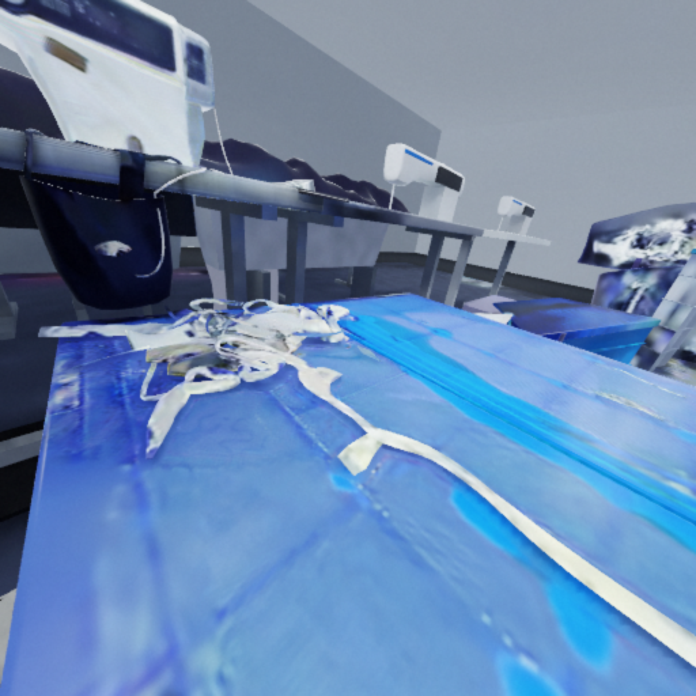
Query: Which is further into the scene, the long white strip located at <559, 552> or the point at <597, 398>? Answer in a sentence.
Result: It would be the point at <597, 398>.
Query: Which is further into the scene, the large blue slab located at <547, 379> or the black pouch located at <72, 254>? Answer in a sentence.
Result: It would be the large blue slab.
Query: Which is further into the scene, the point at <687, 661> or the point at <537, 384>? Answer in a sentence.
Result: It would be the point at <537, 384>.
